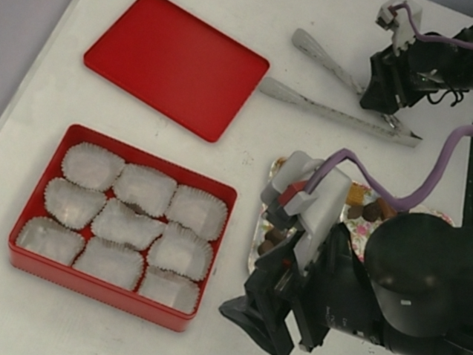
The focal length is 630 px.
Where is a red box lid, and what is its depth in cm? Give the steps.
Location: (181, 73)
Edge pixels: (113, 23), (244, 105)
Size in the image = √((244 − 113)² + (105 − 23)²) = 155 px
True size ≈ 25.2 cm
Distance from the camera = focal length × true size / size in the image = 630 × 25.2 / 155 = 102.4 cm
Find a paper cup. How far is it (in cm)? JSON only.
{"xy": [183, 248], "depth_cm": 86.0}
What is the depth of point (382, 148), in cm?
101.8
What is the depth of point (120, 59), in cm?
98.7
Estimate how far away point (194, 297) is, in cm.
81.6
